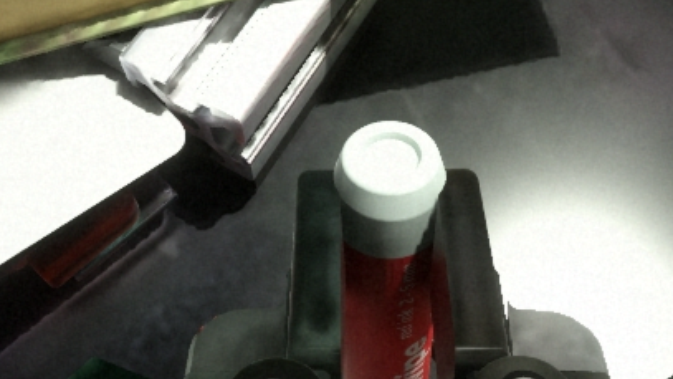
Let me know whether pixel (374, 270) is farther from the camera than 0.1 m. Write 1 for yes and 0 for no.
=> 1
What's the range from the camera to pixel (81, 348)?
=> approximately 0.256 m
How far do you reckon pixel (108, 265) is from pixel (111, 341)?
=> approximately 0.023 m
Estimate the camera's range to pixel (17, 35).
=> approximately 0.236 m
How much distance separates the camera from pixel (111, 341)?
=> approximately 0.257 m
